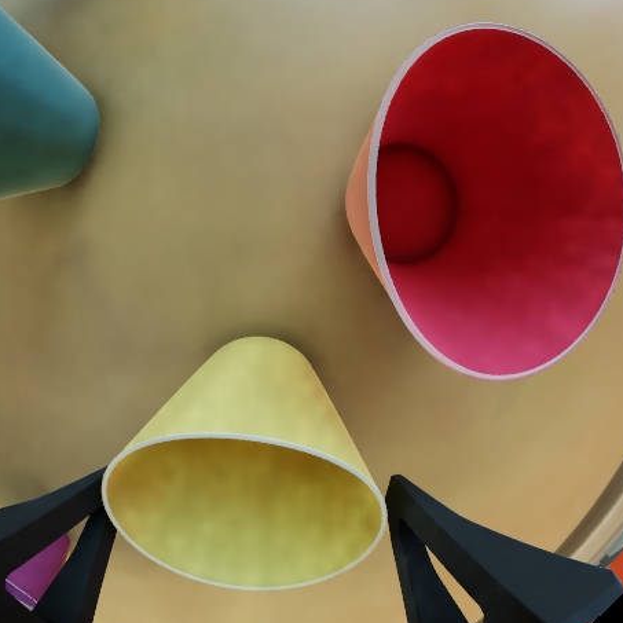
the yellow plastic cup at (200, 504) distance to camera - 110 millimeters.
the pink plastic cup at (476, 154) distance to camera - 106 millimeters.
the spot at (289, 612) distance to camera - 249 millimeters.
